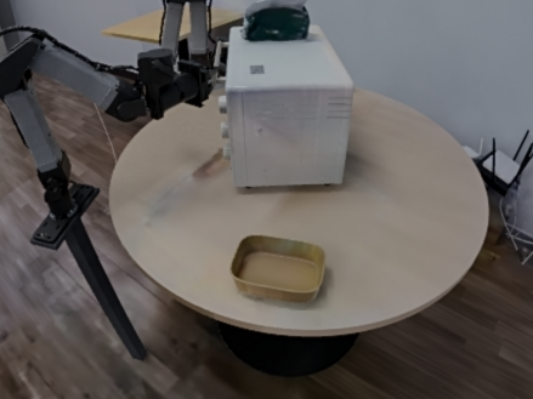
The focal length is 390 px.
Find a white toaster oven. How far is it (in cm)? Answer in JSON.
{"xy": [301, 127], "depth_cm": 78.4}
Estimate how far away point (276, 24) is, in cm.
87.5
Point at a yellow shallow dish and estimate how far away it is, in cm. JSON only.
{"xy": [265, 257], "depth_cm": 76.1}
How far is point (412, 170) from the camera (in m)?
0.958
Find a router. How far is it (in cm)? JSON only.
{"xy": [502, 187], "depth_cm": 142.8}
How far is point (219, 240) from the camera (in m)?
0.802
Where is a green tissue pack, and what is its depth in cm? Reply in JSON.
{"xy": [259, 17], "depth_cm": 86.3}
